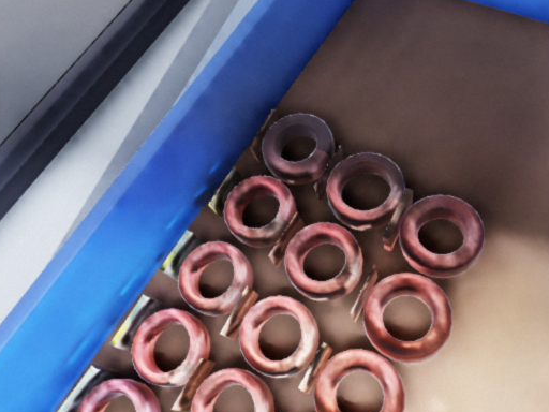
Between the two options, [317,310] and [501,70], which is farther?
[501,70]

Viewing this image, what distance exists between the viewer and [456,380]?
0.662 ft

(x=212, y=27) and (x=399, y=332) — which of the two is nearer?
(x=399, y=332)

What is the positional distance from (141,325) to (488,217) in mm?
174

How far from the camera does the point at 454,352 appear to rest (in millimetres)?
206

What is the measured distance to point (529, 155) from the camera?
23.4 cm

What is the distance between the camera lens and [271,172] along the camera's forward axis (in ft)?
0.847

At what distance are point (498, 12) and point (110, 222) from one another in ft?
0.788

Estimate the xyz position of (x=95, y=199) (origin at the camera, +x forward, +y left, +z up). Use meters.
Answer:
(0.310, 0.111, 0.004)

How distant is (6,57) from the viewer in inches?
12.71

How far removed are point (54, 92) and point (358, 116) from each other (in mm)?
179

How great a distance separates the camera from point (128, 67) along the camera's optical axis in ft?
1.091

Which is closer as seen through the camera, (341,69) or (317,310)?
(317,310)

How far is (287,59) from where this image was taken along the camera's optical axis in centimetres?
28.4

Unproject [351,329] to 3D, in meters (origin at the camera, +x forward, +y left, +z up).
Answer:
(0.222, -0.036, -0.057)

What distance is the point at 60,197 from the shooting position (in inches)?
12.16
